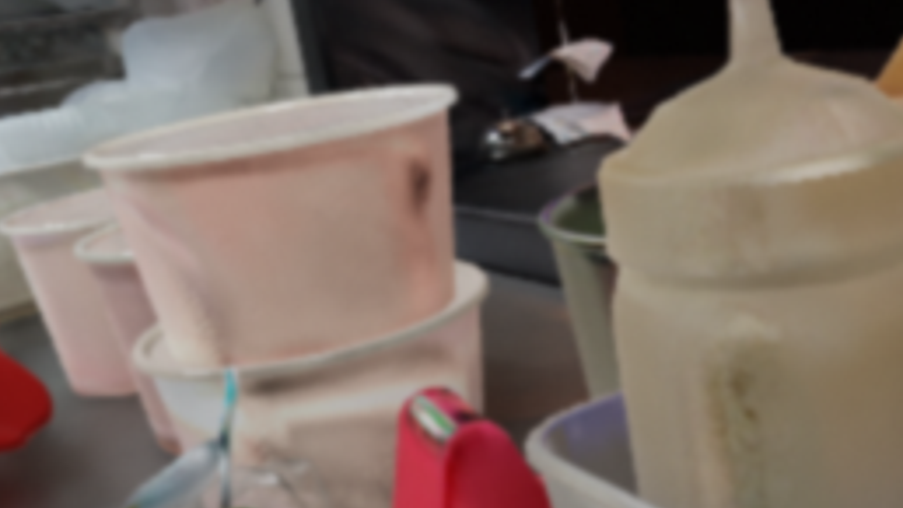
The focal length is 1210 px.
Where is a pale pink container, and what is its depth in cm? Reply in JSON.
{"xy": [351, 211], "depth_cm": 42.6}
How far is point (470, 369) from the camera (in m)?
0.484
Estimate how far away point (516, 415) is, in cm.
57.3
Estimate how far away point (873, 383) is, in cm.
19.8
